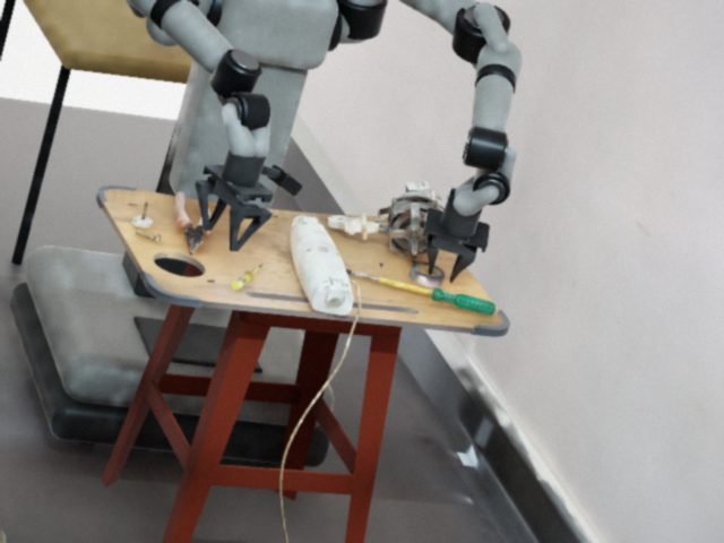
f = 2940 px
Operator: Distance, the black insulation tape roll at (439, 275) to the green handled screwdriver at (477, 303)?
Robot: Estimated: 0.10 meters.
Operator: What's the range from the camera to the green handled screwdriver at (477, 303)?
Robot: Roughly 4.58 meters.
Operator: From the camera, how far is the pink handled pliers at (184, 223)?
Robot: The depth is 4.57 meters.
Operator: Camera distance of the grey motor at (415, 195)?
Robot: It's roughly 4.74 meters from the lens.
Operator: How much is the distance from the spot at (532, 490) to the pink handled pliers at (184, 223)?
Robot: 0.88 meters
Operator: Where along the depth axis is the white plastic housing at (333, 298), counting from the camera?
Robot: Depth: 4.46 meters.
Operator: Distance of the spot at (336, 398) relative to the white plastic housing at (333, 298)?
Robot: Somewhere around 0.96 meters.
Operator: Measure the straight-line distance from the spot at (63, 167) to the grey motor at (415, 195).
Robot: About 1.49 meters apart.
